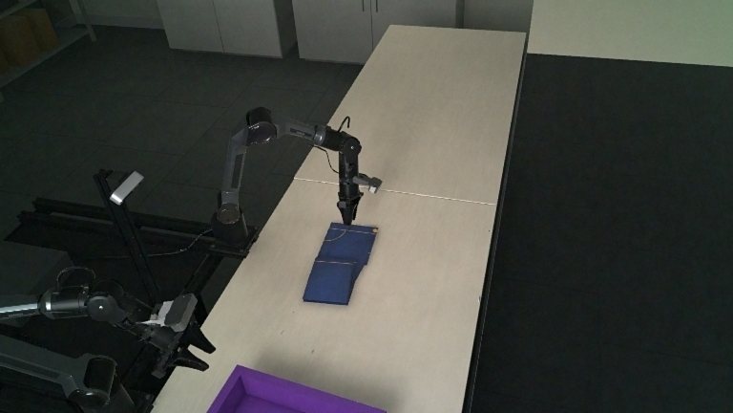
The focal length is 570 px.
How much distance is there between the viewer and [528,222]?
9.459ft

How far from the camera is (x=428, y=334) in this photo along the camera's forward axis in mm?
1450

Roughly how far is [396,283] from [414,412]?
0.396 meters

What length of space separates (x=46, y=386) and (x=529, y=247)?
6.856 feet

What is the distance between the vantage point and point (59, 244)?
179.8 centimetres

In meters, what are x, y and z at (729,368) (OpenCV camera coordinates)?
(1.388, 0.618, 2.177)

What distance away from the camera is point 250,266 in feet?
5.493

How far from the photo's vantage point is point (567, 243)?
9.025ft

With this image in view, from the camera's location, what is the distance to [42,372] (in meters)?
1.132

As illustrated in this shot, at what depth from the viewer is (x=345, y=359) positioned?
4.602 feet

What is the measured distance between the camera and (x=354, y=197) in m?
1.625

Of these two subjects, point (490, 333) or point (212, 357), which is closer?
point (212, 357)

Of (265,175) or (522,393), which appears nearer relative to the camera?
(522,393)

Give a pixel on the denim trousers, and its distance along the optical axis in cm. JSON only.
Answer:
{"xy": [342, 276], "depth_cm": 159.6}

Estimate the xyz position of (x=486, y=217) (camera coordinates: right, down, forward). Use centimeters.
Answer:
(37.6, 3.4, 178.8)

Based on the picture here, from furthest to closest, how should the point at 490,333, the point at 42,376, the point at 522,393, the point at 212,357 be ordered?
the point at 490,333 > the point at 522,393 > the point at 212,357 > the point at 42,376

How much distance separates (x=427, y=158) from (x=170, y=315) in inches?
47.68

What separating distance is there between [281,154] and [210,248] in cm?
183.7
